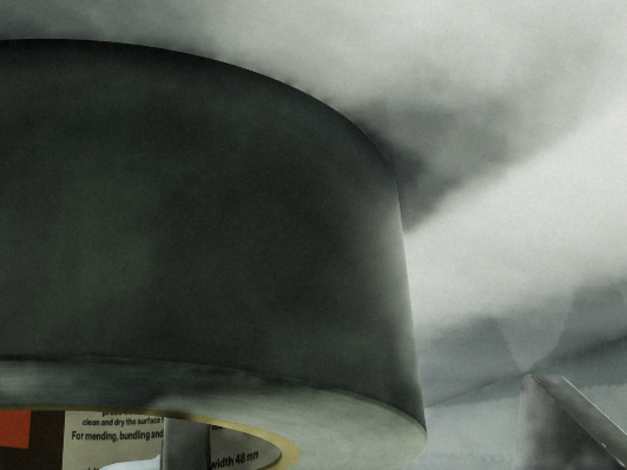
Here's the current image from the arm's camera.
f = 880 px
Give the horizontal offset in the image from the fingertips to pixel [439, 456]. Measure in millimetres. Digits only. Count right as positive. +62
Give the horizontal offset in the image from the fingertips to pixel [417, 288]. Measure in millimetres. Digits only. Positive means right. +26
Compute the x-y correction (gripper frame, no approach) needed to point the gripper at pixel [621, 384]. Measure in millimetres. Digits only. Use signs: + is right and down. +94, +32
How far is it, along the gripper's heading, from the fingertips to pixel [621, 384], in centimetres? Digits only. 8.1
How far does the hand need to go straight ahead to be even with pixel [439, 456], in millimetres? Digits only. 141
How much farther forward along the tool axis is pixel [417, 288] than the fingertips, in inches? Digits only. 2.2
